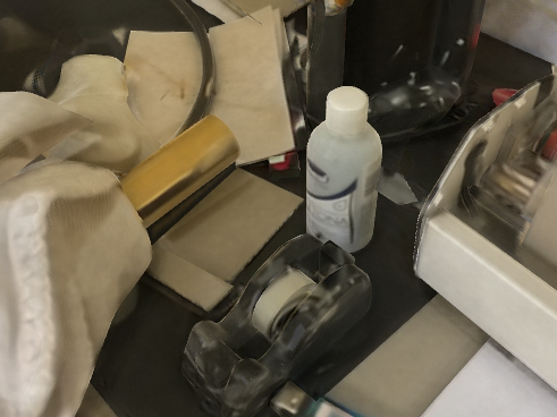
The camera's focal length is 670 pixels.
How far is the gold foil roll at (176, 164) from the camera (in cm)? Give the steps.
Physical size ~ 3.3 cm
Endpoints: (163, 146), (196, 190)
Apparent size = sqrt((196 - 163)**2 + (190 - 146)**2) = 55 px
Depth = focal length * physical size / apparent size = 670 * 3.3 / 55 = 40.2 cm
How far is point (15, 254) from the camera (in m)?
0.29
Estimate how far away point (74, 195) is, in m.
0.32
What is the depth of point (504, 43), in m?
0.56
